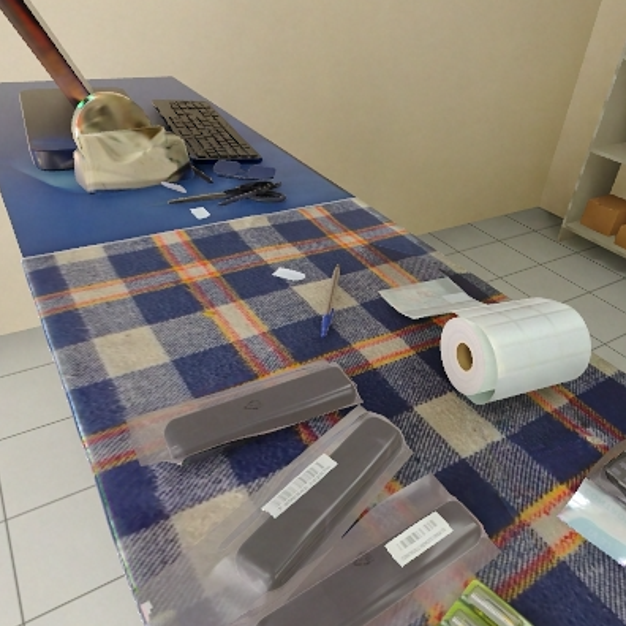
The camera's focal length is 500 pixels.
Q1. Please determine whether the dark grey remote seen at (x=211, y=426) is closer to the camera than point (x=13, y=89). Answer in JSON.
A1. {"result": true}

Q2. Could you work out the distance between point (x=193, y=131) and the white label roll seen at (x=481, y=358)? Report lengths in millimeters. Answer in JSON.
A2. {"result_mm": 876}

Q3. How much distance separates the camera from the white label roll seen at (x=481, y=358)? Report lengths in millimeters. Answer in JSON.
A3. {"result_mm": 440}

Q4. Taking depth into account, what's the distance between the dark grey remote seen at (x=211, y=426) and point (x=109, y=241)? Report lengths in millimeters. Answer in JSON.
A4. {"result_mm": 423}

